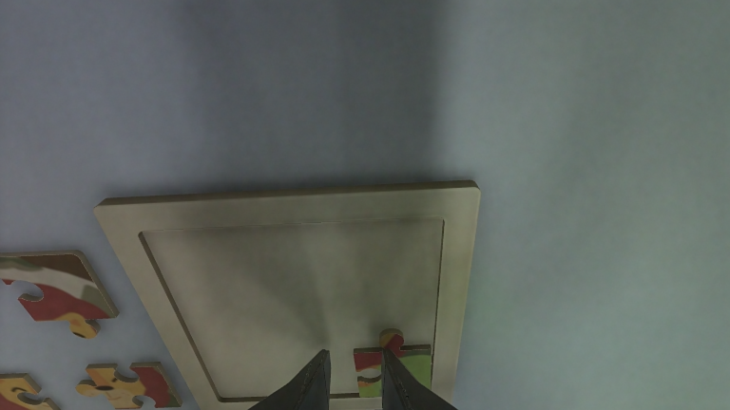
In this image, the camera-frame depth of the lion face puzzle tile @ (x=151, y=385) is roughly 146 mm.
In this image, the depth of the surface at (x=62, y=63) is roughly 83 mm.
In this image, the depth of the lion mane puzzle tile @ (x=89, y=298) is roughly 119 mm.
